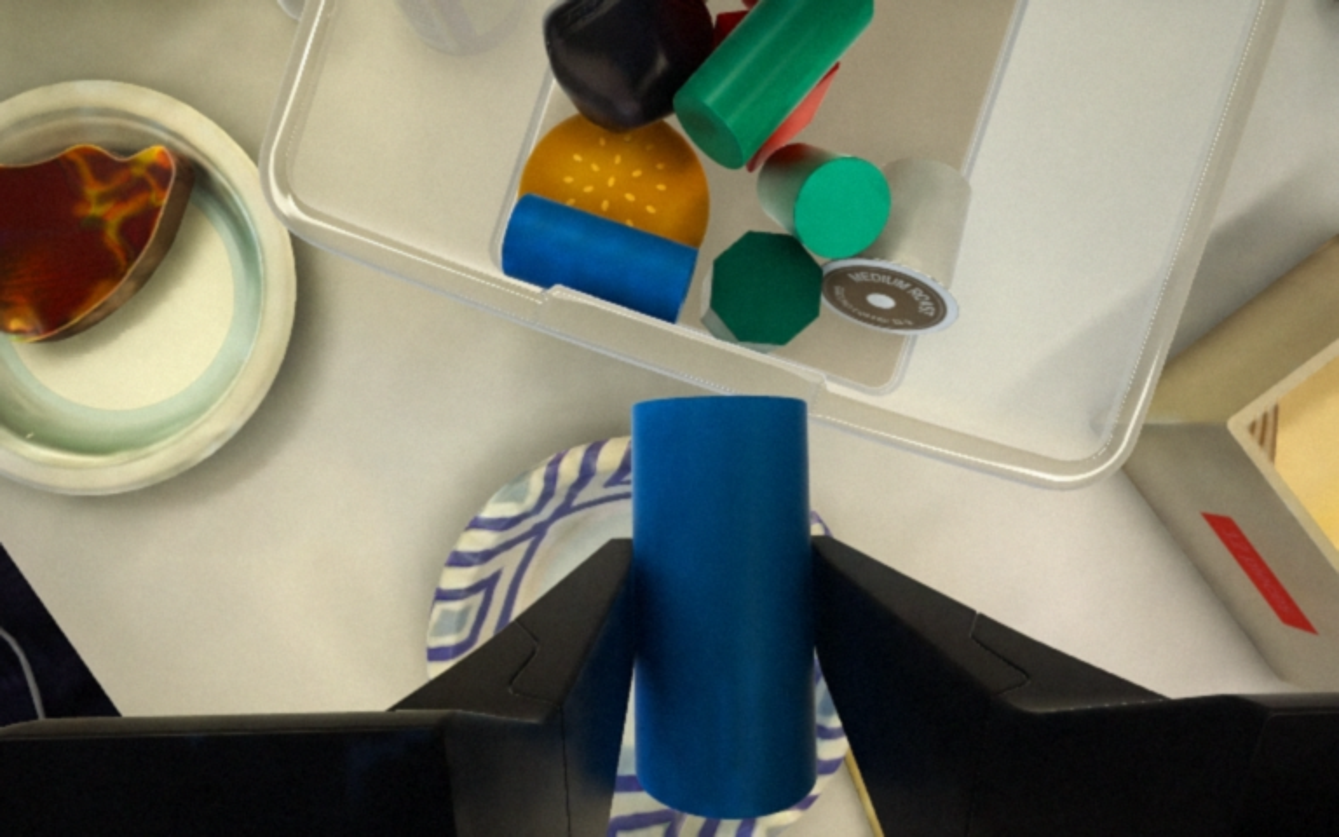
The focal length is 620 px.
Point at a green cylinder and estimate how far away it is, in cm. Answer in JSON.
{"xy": [766, 60], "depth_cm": 17.7}
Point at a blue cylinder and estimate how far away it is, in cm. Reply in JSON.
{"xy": [734, 527], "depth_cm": 8.9}
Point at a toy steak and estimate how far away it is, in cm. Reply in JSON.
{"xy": [58, 227], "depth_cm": 22.6}
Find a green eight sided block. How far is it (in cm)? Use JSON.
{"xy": [768, 299], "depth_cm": 21.0}
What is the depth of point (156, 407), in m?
0.241
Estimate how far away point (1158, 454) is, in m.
0.221
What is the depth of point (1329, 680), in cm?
22.2
